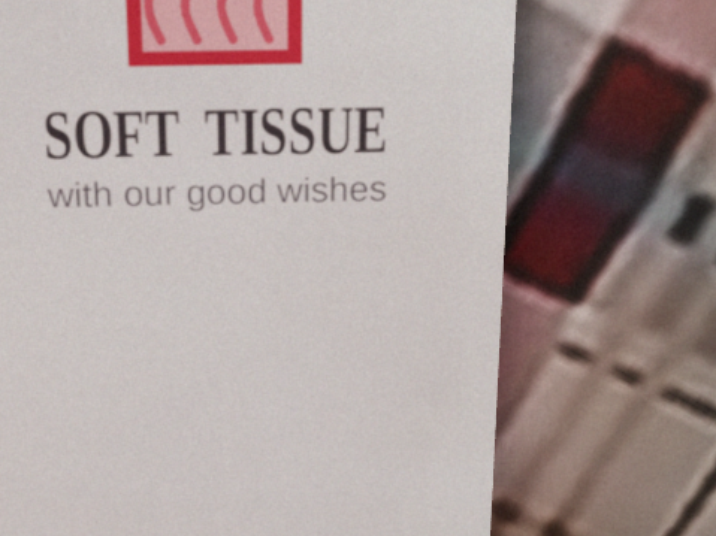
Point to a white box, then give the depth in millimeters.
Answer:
(304, 314), 108 millimeters

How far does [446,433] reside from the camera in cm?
11.2

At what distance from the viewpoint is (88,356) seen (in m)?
0.11

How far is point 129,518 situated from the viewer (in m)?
0.11

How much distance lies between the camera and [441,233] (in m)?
0.11

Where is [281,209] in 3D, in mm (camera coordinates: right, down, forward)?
(-5, -4, 105)

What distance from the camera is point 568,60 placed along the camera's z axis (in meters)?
0.12

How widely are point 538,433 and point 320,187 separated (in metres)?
0.04

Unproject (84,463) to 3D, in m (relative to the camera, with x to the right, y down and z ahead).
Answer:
(-0.020, 0.014, 0.110)

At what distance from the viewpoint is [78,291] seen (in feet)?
0.34

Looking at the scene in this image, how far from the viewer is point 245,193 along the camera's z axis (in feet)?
0.34

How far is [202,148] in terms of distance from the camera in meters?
0.10
